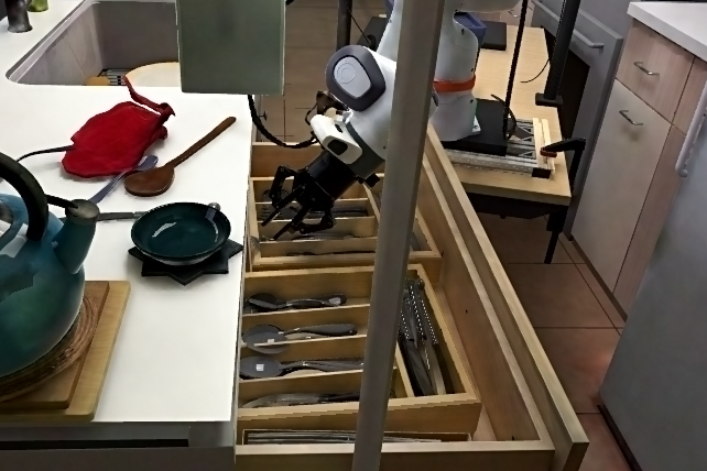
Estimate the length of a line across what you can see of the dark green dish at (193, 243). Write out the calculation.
True size ≈ 12.3 cm
Edges: (131, 233), (230, 233)
Size in pixels = 230 - 131 = 99 px
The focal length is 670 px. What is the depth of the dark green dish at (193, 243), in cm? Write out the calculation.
Depth = focal length * true size / size in pixels = 670 * 12.3 / 99 = 83.2 cm
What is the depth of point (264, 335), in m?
0.97
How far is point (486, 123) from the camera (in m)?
1.61
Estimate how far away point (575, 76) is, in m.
2.45
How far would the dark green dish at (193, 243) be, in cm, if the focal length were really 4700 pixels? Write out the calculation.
Depth = focal length * true size / size in pixels = 4700 * 12.3 / 99 = 583.9 cm
